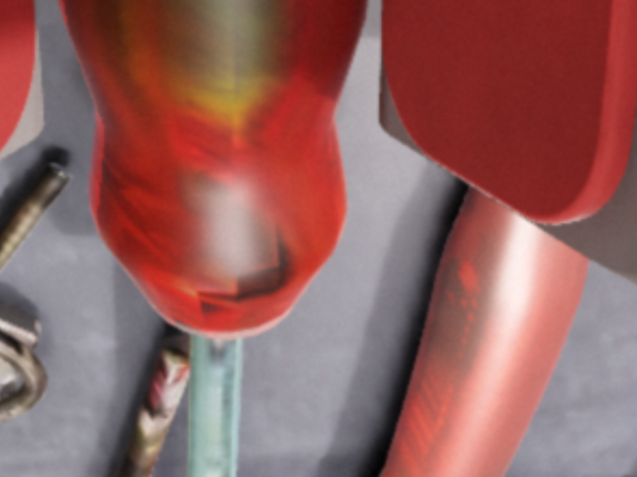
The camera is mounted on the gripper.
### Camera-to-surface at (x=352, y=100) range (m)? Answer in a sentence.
From the viewpoint of this photo, the surface at (x=352, y=100) is 0.163 metres away.

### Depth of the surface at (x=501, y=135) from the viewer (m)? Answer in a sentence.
Relative to the camera, the surface at (x=501, y=135) sits at a depth of 0.116 metres.

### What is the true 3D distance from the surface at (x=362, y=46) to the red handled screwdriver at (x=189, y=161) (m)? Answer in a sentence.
The distance from the surface at (x=362, y=46) to the red handled screwdriver at (x=189, y=161) is 0.029 metres.

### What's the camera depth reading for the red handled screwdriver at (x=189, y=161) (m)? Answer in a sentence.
By my estimate, the red handled screwdriver at (x=189, y=161) is 0.138 metres from the camera.

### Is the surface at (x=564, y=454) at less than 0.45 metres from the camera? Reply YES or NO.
YES

